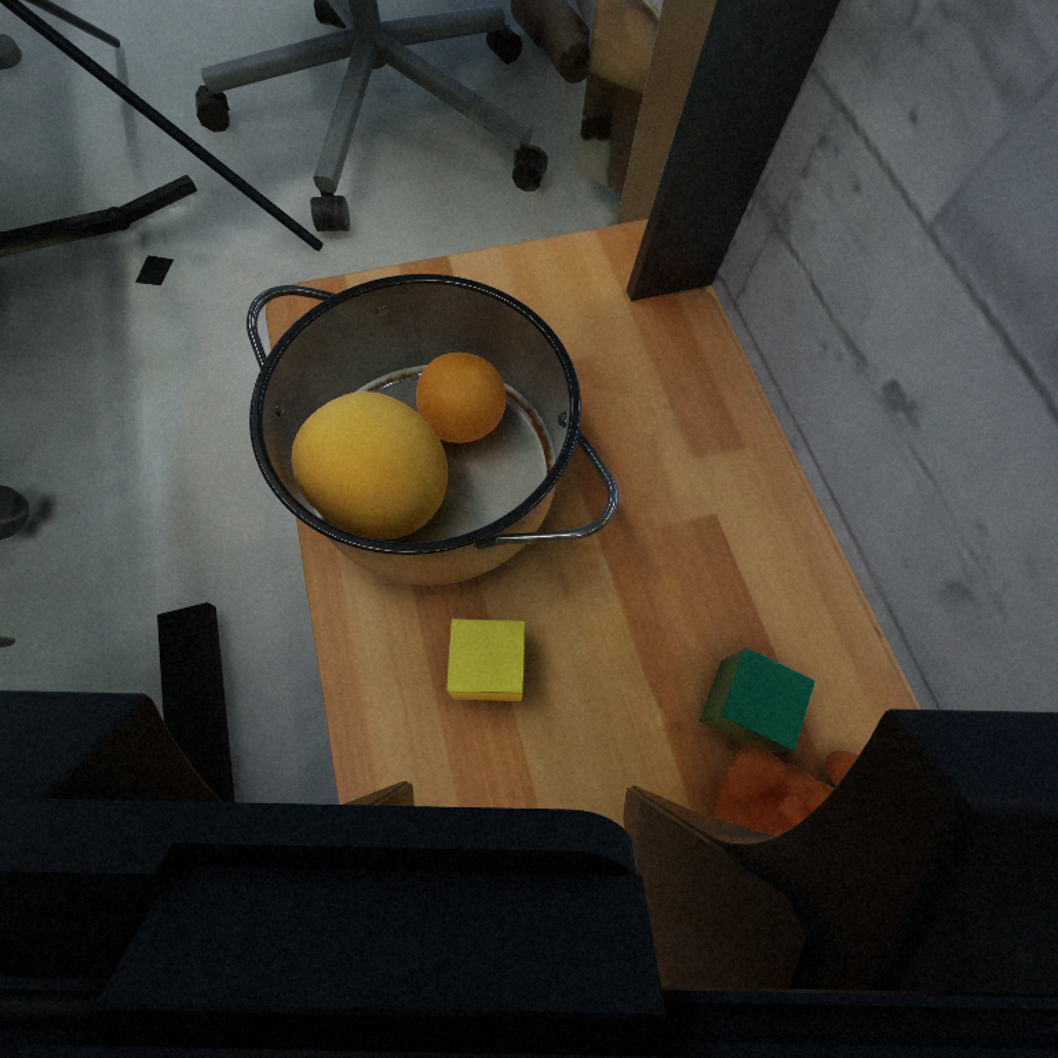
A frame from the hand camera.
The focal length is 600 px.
### How wide is the yellow ball at column 351, row 473 where the fingers would close on it? In inches, please. Just the number.
2.5

### How wide is the green block at column 745, row 693 where the fingers would close on it? In inches, please. Just the number.
1.5

### How wide is the yellow block at column 477, row 649 where the fingers would close on it? In inches, please. Just the number.
1.1

